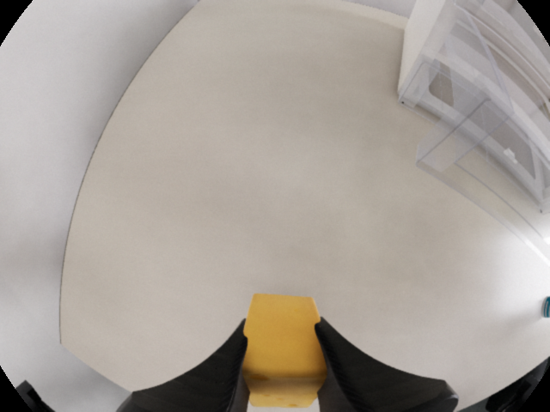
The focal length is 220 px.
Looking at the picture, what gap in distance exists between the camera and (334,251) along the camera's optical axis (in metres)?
0.176

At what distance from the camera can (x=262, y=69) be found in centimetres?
23.5

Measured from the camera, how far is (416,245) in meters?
0.173

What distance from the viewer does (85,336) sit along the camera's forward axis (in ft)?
0.506

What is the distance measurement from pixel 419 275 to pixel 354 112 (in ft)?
0.586

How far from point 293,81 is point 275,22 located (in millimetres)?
162

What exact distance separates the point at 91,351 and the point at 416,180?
40.9 centimetres

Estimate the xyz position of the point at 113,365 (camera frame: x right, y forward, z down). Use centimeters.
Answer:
(-17.7, 14.7, 17.4)

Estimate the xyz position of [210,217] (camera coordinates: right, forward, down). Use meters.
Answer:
(-0.057, 0.187, 0.010)

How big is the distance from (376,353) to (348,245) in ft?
0.346

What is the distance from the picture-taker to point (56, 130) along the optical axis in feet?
0.483

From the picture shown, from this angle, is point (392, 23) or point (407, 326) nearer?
point (407, 326)

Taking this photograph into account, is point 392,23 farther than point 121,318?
Yes

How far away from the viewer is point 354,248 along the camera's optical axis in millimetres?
176

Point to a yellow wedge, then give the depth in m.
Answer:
(285, 370), 0.055 m

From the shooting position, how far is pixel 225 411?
0.096 feet

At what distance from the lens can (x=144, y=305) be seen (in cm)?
16.7

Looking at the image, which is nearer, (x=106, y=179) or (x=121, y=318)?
(x=121, y=318)
